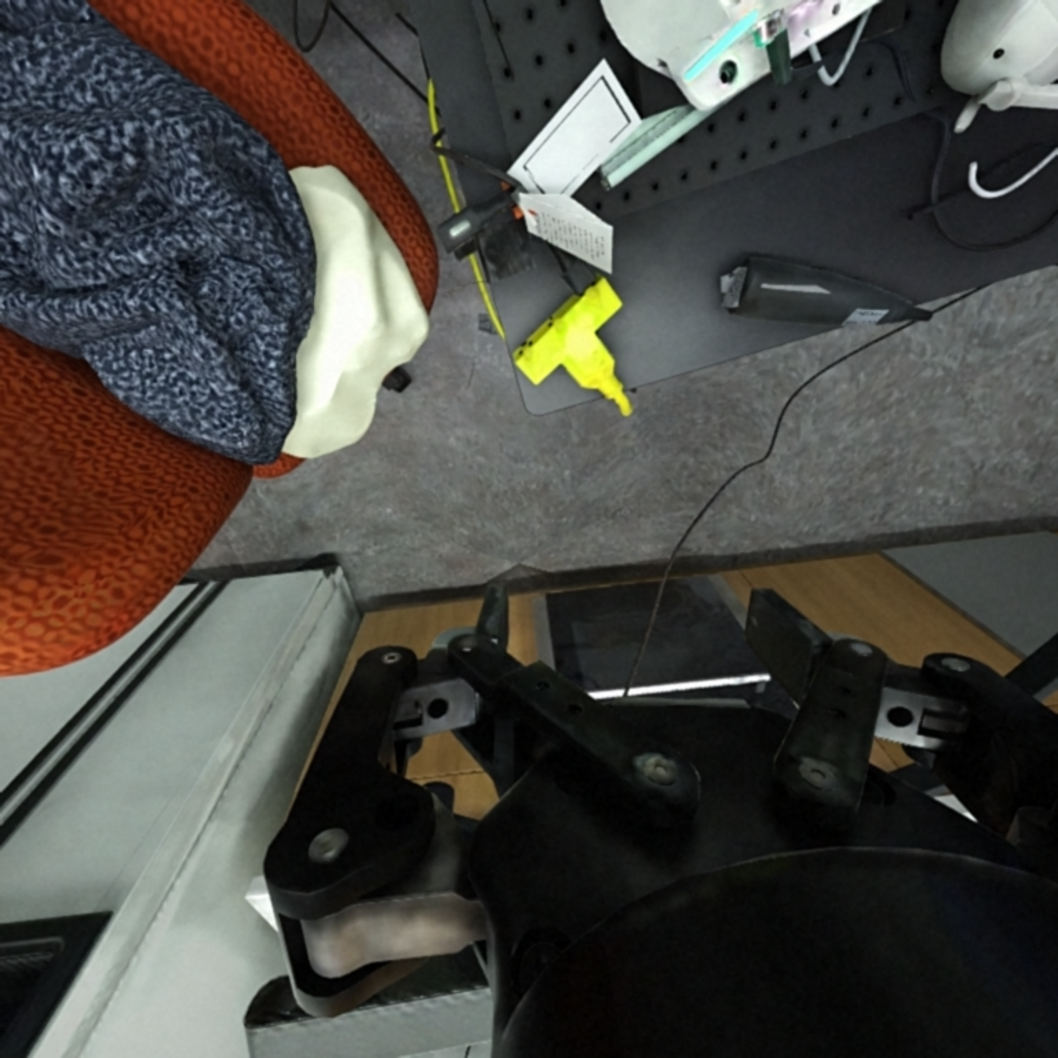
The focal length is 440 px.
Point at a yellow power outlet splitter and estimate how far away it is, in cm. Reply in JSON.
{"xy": [582, 312], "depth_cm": 40.3}
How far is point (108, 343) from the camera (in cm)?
49.9
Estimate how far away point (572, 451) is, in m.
1.315
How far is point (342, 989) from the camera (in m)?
0.064
